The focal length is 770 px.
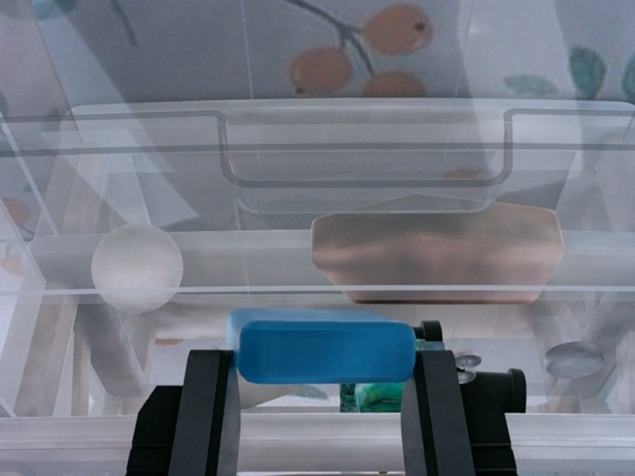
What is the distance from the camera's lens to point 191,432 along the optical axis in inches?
4.28

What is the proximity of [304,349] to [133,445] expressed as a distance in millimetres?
29

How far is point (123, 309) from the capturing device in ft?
0.696

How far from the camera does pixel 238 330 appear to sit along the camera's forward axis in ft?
0.385

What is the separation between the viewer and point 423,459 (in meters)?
0.107

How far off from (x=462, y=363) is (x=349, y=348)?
0.520 ft

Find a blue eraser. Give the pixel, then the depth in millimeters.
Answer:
[335, 338], 113 millimeters

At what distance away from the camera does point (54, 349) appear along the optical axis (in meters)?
0.234

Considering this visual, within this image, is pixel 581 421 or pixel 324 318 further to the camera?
pixel 581 421

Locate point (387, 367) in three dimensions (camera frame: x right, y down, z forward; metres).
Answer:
(0.010, 0.019, 0.114)

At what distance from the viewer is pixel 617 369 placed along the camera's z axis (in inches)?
10.93

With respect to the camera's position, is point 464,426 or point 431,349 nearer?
point 464,426

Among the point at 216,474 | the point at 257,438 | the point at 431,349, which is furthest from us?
the point at 431,349

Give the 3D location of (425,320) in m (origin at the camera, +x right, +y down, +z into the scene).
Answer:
(0.037, 0.028, 0.260)

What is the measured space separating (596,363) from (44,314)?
0.625ft

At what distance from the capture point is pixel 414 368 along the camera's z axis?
0.117m

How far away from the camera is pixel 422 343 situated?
25.0cm
